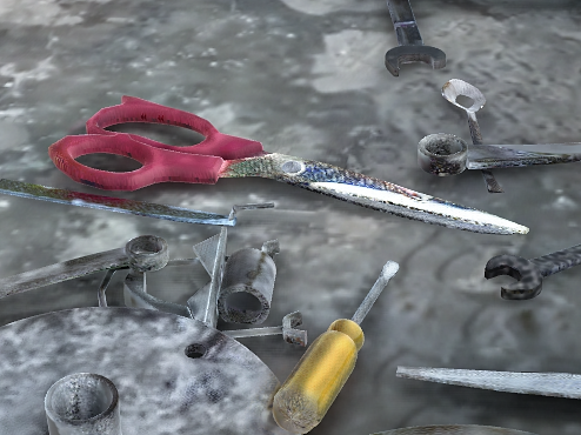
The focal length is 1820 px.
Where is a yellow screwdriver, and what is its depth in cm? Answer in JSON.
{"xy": [304, 395], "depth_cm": 63.7}
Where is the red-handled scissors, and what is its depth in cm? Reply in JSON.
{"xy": [311, 175], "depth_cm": 79.8}
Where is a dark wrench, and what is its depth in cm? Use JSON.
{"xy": [402, 25], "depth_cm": 93.1}
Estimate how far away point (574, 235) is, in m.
0.76
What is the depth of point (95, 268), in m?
0.72
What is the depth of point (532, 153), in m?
0.81
